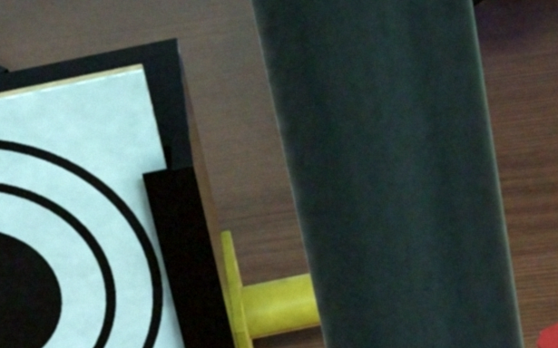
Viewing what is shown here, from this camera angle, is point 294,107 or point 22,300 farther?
point 22,300

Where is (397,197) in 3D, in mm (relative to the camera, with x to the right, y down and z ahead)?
(13, 2, 222)

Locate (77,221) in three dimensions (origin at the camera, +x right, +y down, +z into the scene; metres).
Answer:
(-0.055, 0.013, 0.569)

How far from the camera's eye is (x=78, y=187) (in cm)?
56.4

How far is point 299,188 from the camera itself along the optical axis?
22.9cm

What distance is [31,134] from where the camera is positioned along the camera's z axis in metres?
0.56

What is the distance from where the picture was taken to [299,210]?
0.23 metres

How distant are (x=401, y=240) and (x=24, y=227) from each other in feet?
1.16

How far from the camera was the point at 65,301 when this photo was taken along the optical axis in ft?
1.91

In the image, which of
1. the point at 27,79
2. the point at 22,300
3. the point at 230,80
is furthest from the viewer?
the point at 230,80

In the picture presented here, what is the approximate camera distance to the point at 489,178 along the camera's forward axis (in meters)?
0.23

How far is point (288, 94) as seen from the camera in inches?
8.68

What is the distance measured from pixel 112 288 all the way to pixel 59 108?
58 millimetres

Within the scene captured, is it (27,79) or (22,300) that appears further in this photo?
(27,79)

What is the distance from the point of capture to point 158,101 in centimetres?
59.3

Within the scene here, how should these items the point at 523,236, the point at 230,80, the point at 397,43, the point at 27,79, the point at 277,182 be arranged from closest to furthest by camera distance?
the point at 397,43, the point at 27,79, the point at 523,236, the point at 277,182, the point at 230,80

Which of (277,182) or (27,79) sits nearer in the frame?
(27,79)

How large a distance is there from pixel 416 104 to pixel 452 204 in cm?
1.4

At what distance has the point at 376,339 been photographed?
23.4 cm

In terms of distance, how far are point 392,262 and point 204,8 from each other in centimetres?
64.3

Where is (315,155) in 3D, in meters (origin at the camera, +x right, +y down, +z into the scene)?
(0.004, -0.002, 0.223)

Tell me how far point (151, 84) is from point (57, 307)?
7.0cm

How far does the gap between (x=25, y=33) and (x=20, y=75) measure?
256 mm
